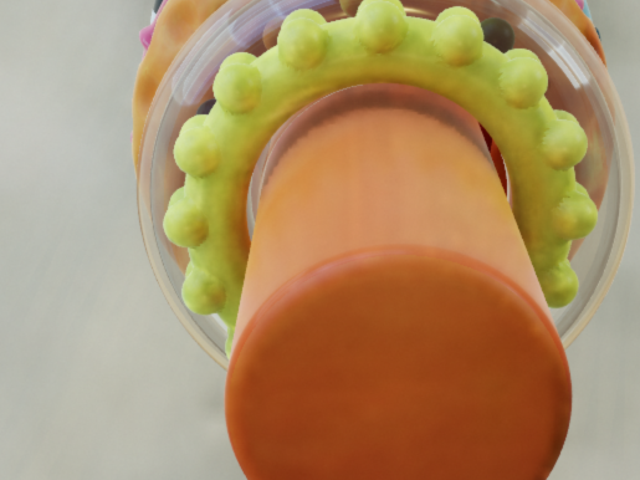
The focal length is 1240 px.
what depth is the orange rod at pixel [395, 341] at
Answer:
13.4 centimetres
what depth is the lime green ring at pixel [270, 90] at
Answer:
18.4 centimetres
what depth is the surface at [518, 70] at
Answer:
18.1 centimetres
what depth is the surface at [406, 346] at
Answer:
13.4 centimetres
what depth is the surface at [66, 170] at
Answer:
33.1 centimetres
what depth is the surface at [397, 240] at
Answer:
13.4 centimetres
